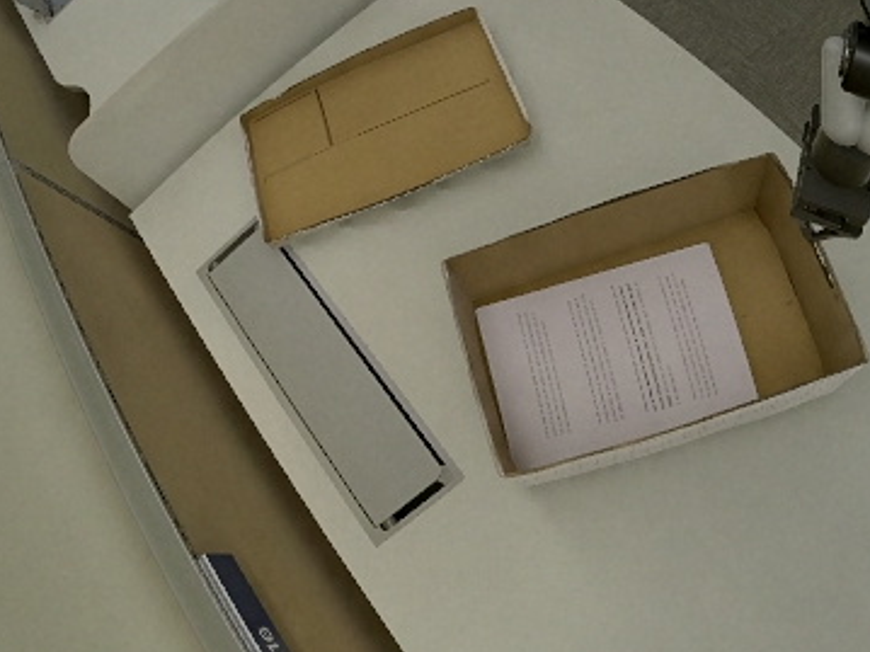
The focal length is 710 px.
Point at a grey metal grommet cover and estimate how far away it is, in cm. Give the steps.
Location: (335, 415)
Edges: (291, 397), (353, 351)
Size in the image = sqrt((353 - 291)^2 + (397 - 351)^2) = 77 px
True size: about 10.4 cm
Distance = focal length * true size / size in the image = 710 * 10.4 / 77 = 95.9 cm
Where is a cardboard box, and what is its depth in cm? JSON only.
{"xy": [752, 212], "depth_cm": 76.2}
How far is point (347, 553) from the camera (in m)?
0.867
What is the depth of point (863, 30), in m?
0.371
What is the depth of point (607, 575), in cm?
75.2
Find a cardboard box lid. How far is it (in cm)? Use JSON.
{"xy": [401, 141], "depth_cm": 94.8}
